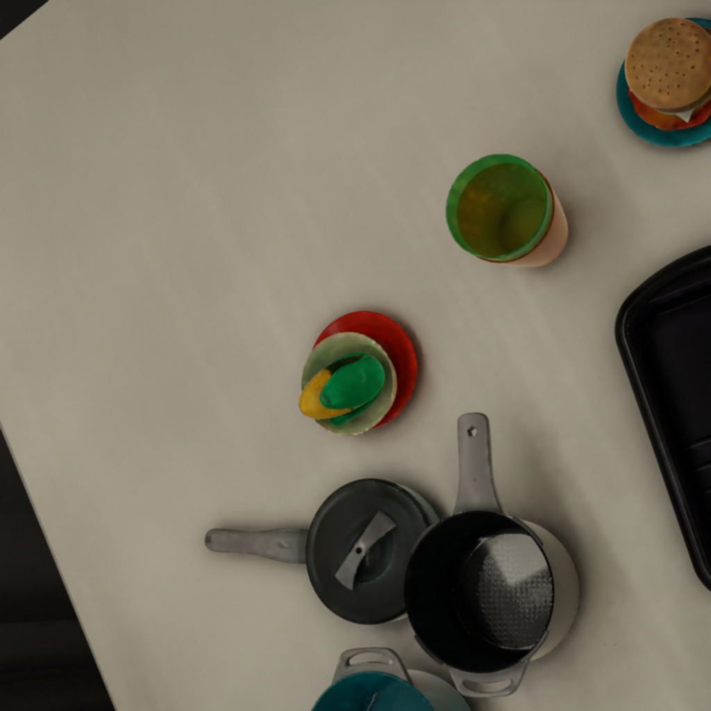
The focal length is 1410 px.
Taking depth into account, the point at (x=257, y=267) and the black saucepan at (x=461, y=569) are 318mm apart.
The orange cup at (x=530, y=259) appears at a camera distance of 1046mm.
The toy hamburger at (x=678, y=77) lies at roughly 1012mm from the camera.
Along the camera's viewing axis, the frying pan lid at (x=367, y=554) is 1111mm out.
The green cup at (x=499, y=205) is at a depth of 1095mm.
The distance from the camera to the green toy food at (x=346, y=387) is 1099mm.
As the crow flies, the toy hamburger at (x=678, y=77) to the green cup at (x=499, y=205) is 168mm.
